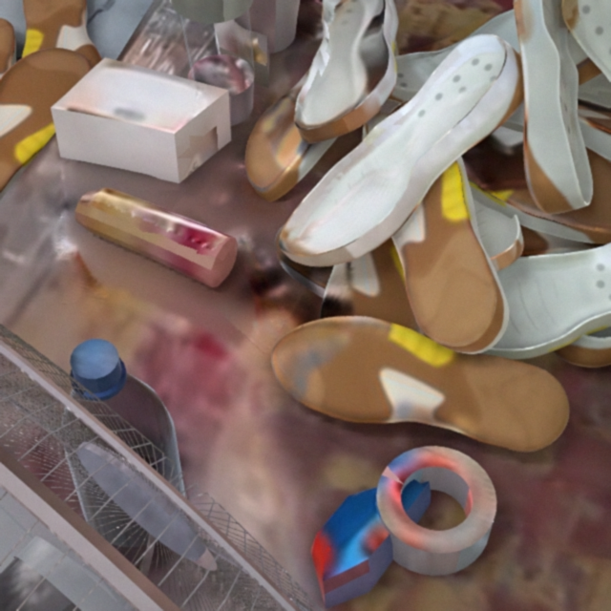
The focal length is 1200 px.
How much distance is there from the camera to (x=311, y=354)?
1.074 meters

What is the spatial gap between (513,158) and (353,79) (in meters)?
0.199

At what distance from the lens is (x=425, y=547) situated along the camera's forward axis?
3.179 feet

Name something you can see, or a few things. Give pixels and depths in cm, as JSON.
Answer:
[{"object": "white box", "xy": [186, 112], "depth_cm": 121.8}, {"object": "blue block", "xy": [374, 540], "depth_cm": 97.6}]

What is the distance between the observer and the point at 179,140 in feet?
3.986

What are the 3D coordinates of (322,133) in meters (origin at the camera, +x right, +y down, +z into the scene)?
(0.016, -0.165, 1.148)

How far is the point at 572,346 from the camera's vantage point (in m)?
1.100

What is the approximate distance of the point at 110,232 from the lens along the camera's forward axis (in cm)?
118.7

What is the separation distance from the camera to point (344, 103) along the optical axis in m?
1.203

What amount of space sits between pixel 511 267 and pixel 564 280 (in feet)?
0.164

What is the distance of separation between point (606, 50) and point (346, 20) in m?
0.333

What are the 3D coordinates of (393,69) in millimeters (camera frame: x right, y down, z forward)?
(90, -241, 1219)

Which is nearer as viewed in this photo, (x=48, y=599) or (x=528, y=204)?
(x=48, y=599)

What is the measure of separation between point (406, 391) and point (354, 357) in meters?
0.055

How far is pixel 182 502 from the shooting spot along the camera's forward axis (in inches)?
17.87

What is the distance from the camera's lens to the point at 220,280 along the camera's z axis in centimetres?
116.7

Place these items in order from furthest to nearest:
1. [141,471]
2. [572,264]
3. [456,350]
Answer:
[572,264] > [456,350] > [141,471]

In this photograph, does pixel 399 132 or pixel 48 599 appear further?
pixel 399 132
